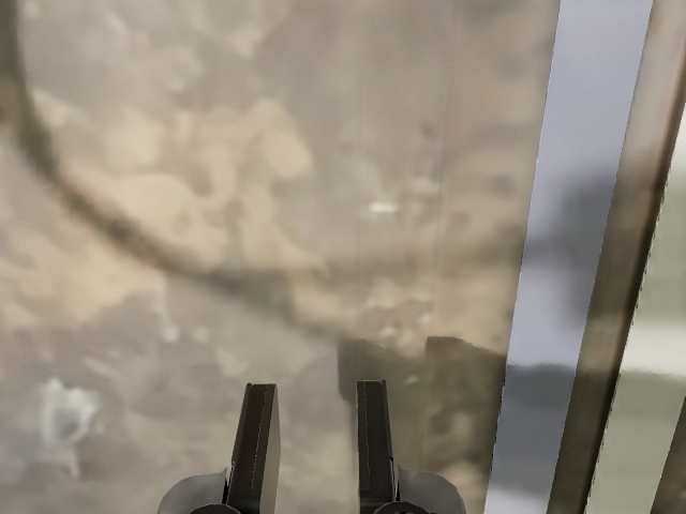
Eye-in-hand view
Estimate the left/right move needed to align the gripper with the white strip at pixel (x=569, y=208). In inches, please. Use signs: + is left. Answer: -2.5
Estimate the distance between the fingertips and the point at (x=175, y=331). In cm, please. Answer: 5.1
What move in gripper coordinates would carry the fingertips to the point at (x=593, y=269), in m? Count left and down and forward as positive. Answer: [-0.071, -0.024, 0.028]
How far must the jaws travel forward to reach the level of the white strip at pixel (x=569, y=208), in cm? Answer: 2.8
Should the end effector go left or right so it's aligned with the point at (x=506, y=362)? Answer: right
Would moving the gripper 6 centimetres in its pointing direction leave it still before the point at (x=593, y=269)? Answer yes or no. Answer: no
